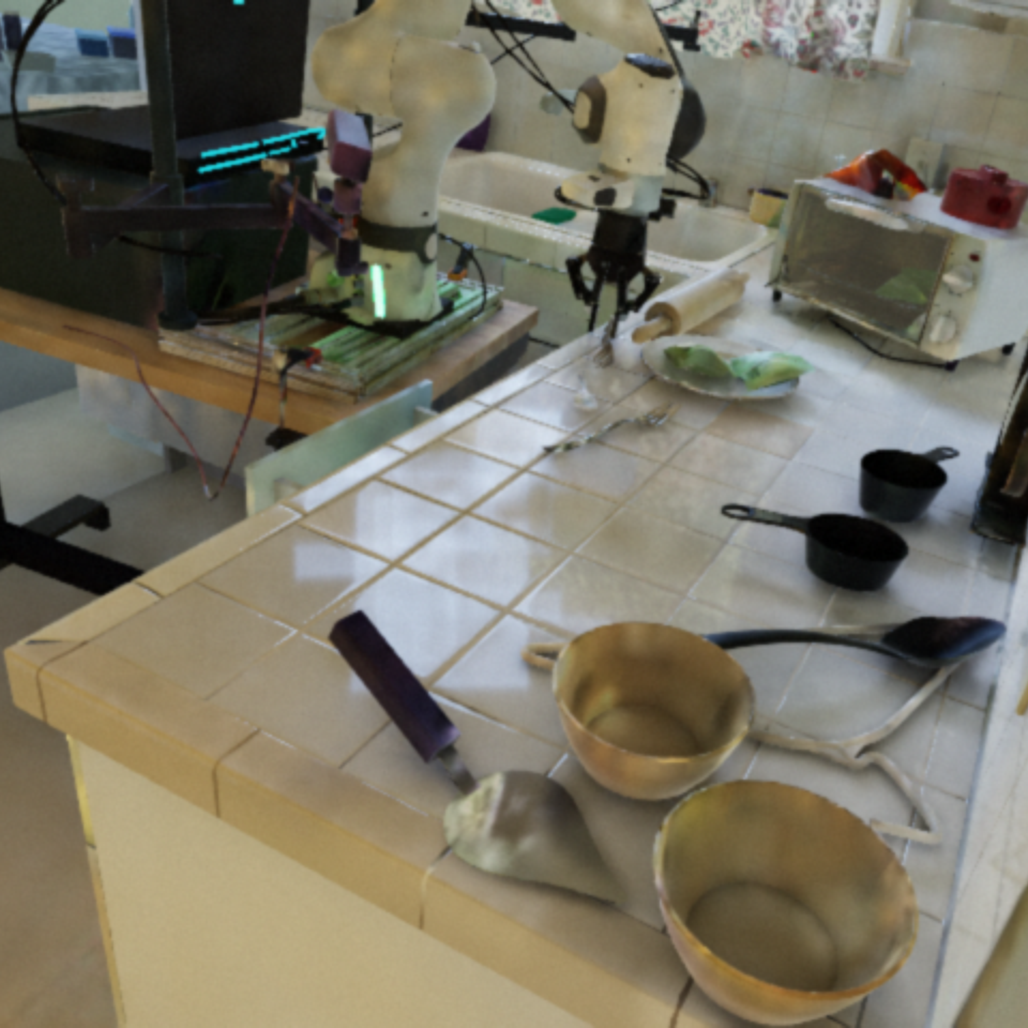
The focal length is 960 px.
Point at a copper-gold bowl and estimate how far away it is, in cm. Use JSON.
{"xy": [832, 926], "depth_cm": 54.7}
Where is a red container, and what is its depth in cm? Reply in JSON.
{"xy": [992, 200], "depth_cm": 141.8}
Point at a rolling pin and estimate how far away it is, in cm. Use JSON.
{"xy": [701, 300], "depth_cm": 143.1}
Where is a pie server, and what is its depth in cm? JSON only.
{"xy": [530, 810], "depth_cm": 59.4}
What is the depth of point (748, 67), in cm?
213.8
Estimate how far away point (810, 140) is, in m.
2.141
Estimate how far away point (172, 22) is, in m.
1.317
